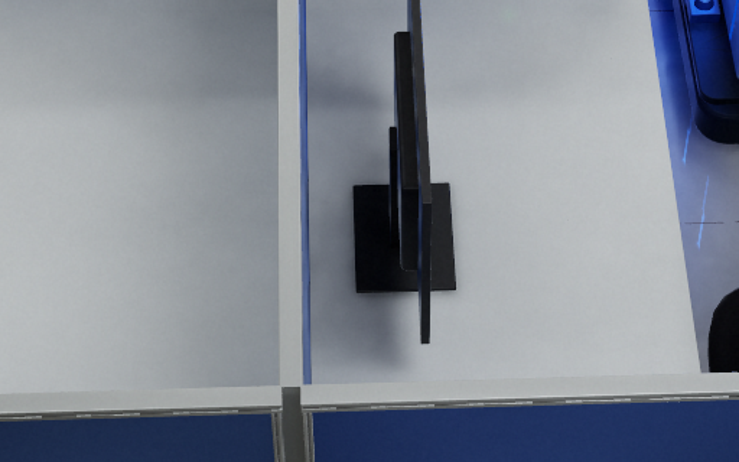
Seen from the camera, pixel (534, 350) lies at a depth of 11.7 ft.
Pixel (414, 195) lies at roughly 11.0 ft from the camera.
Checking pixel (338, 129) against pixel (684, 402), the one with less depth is pixel (684, 402).
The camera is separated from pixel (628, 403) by 9.8 ft.
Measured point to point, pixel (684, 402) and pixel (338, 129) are 3.5 ft apart.
